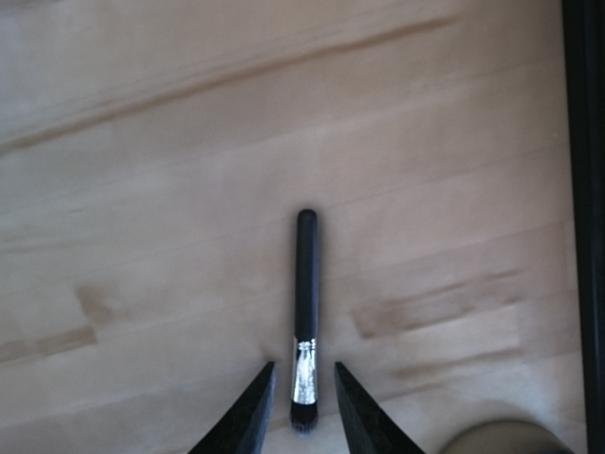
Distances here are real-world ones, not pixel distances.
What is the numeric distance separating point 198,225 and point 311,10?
0.125m

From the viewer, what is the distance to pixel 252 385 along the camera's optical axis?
88 millimetres

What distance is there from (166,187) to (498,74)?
18.7 cm

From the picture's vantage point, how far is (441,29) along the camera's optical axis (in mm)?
91

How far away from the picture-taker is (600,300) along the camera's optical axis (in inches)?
4.20

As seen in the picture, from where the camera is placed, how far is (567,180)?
103mm

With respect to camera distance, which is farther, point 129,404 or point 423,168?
point 129,404

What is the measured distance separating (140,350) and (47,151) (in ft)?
0.412

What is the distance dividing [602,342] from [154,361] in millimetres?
276

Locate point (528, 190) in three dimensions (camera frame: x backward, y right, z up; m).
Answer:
(-0.104, 0.128, 0.021)

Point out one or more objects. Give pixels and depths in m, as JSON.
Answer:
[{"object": "thick makeup brush", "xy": [306, 358], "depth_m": 0.104}]

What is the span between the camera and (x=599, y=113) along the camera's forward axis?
0.292 ft

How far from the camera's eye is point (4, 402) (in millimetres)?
125

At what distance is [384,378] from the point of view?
0.403ft

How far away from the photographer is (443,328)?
0.117 m

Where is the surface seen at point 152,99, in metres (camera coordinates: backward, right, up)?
(-0.096, -0.078, 0.067)

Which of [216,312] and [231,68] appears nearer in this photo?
[231,68]
